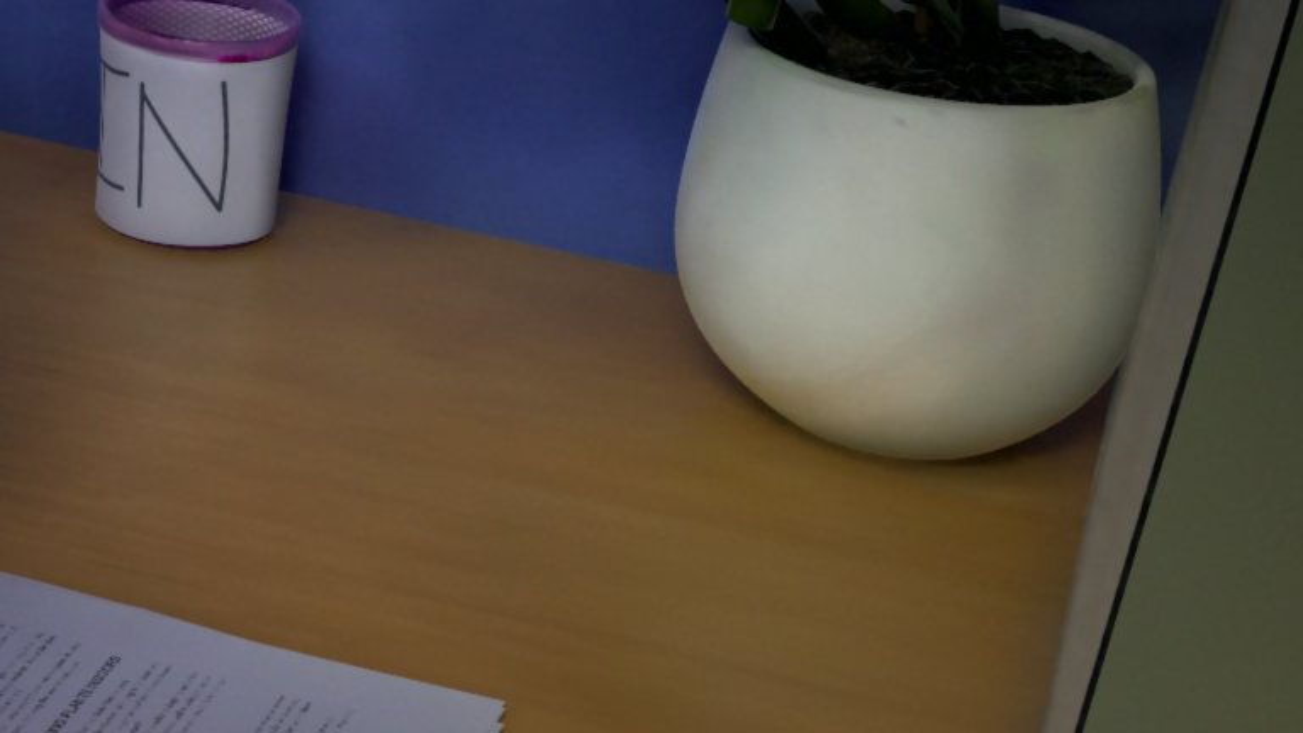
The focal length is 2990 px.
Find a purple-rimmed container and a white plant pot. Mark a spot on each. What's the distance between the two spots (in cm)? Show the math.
Purple-rimmed container: at (201, 179), depth ≈ 129.5 cm
White plant pot: at (983, 299), depth ≈ 112.8 cm
Difference in the image plane ≈ 32.5 cm
Depth difference = 129.5 - 112.8 = 16.7 cm
Total distance = sqrt(difference in the image plane^2 + depth difference^2) = sqrt(32.5^2 + 16.7^2) = 36.5 cm
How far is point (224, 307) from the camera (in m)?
1.25
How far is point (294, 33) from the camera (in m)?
1.30
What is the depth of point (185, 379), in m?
1.18
